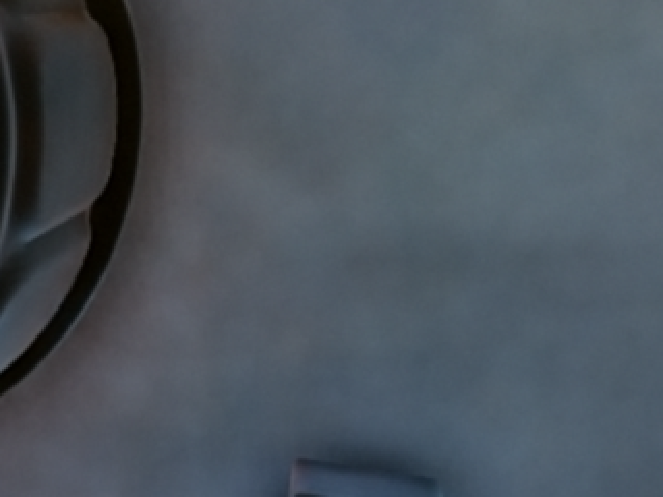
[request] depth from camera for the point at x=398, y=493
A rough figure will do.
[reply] Roughly 13 centimeters from the viewpoint.
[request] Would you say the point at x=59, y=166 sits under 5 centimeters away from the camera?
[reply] nope
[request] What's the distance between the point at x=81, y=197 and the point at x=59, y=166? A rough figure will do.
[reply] It's about 1 centimeter.
